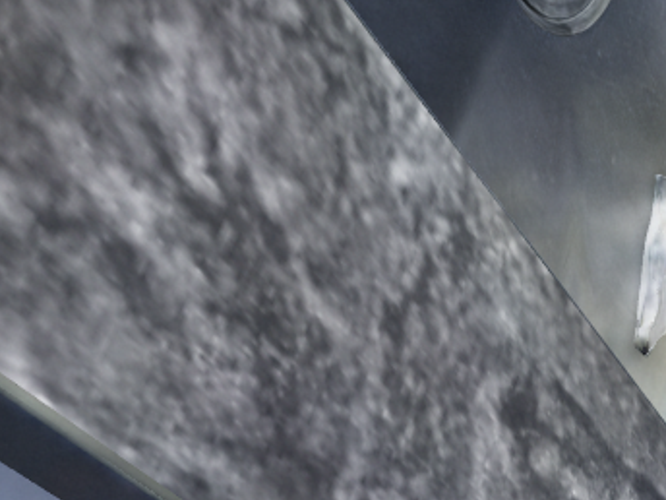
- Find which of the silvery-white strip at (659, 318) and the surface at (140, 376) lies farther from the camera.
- the silvery-white strip at (659, 318)
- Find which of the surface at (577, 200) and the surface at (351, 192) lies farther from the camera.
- the surface at (577, 200)
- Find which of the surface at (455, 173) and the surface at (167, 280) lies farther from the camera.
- the surface at (455, 173)
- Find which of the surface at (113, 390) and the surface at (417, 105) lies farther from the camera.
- the surface at (417, 105)
